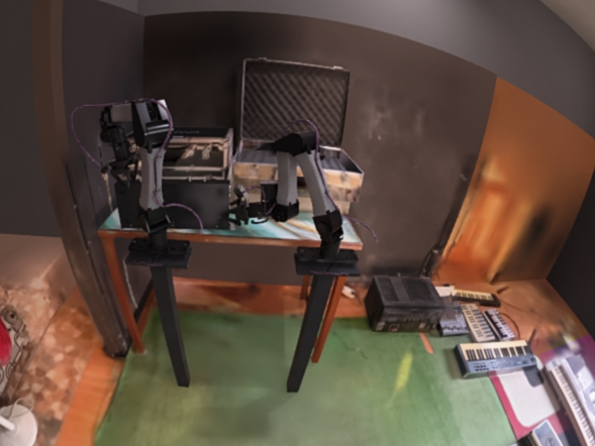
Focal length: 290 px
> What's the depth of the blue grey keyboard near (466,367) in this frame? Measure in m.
about 1.44 m
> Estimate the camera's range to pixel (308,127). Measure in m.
about 1.45 m
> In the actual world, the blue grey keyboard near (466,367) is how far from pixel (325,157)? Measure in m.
about 1.50 m
